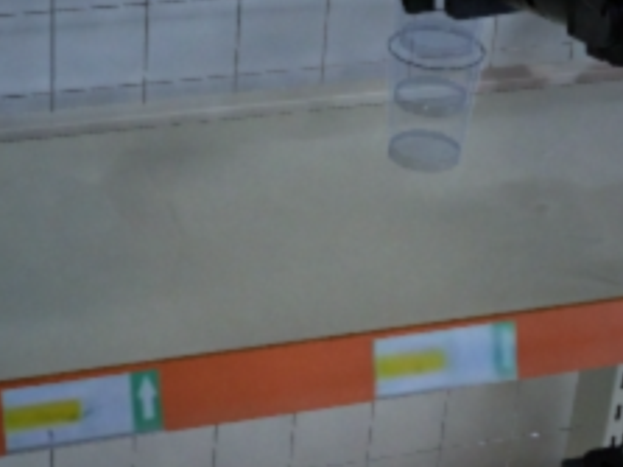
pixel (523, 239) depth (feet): 4.5
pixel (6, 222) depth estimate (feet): 4.4
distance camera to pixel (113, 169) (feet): 4.6
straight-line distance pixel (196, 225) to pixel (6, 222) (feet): 0.4
